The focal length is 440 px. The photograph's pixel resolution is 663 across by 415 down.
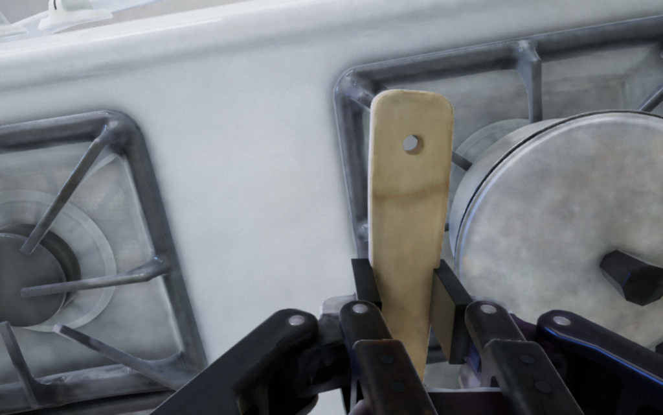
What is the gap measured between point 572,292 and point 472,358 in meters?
0.137

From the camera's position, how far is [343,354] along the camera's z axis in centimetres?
12.1

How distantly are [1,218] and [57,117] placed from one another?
0.372 ft

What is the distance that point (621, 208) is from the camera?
228 millimetres

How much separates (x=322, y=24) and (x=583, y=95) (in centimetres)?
21.1

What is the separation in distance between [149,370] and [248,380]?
0.294 metres

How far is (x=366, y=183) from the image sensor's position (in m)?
0.326

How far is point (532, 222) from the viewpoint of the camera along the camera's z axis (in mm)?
232

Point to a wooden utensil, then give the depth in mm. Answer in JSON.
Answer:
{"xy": [413, 194], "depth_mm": 152}

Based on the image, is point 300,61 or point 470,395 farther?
point 300,61

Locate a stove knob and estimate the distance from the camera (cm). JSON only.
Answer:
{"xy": [66, 9], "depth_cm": 33.3}

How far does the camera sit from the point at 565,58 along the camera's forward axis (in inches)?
12.05

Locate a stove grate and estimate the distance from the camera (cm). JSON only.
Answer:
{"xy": [403, 71], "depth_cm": 29.8}

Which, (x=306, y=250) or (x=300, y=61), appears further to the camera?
(x=306, y=250)

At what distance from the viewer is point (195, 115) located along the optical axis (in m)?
0.313

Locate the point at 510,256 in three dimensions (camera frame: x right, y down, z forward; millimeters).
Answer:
(98, 27, 239)

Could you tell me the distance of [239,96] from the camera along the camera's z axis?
1.015 ft

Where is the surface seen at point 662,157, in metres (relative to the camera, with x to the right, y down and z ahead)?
(0.171, -0.026, 0.227)

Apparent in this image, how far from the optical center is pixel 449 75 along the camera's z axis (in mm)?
306
